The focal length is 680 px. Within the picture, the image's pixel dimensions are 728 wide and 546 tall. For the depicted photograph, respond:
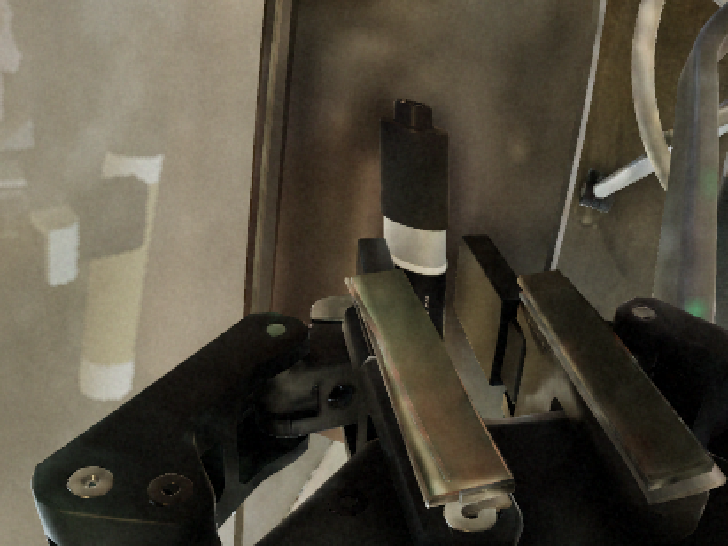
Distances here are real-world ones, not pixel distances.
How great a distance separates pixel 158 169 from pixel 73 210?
0.03 meters

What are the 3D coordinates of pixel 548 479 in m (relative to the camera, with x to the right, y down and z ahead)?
(0.025, 0.029, 0.088)

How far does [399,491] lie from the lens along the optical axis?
0.08 m

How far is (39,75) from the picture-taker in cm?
8.9

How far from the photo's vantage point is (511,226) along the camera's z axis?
0.560 ft

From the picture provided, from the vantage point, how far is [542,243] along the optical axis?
169mm

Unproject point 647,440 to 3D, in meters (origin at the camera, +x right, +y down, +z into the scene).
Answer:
(0.035, 0.022, 0.079)

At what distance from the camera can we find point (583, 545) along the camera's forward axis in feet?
0.25

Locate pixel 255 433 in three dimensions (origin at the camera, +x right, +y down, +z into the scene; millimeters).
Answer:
(-20, 32, 128)

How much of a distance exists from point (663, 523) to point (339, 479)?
41 mm

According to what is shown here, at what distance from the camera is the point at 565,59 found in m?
0.15

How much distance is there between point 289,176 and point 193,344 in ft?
0.18

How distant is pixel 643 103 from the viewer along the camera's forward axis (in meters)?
0.72

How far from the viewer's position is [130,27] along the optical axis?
0.11 metres

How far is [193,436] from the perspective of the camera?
0.300 ft
